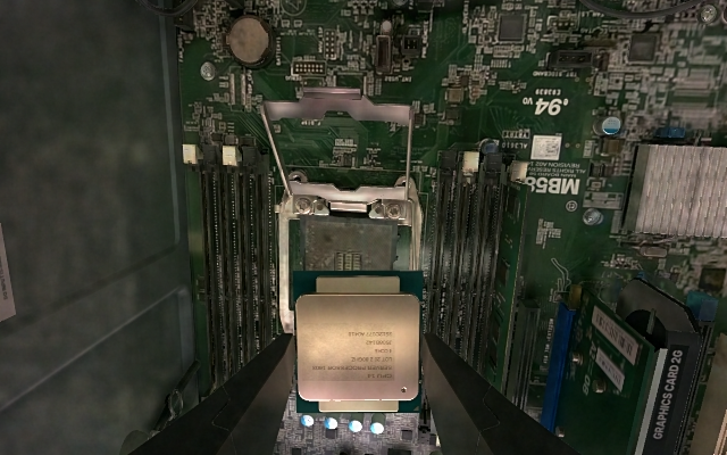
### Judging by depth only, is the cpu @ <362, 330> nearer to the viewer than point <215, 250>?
yep

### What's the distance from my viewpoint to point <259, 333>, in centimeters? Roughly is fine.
23 centimeters

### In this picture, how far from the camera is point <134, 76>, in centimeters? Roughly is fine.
18 centimeters

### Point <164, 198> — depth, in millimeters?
212 millimeters

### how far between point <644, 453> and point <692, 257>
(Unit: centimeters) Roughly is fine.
10 centimeters

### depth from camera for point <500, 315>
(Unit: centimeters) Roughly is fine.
20 centimeters

